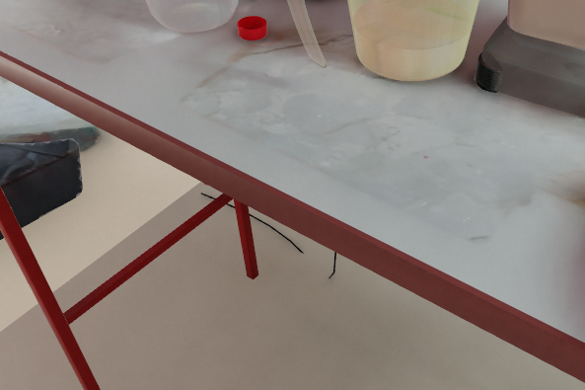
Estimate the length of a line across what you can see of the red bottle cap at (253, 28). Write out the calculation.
Physical size: about 3.0 cm
Opposite edges: (237, 28), (267, 28)
Size in the image = 267 - 237 = 30 px
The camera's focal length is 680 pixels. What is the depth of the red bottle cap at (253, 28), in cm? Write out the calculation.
Depth = focal length * physical size / size in the image = 680 * 3.0 / 30 = 68.0 cm
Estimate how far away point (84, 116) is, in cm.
65.9
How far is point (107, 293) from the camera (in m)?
1.334
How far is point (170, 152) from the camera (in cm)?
60.2
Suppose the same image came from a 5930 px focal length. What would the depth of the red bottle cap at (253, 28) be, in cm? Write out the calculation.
Depth = focal length * physical size / size in the image = 5930 * 3.0 / 30 = 593.0 cm
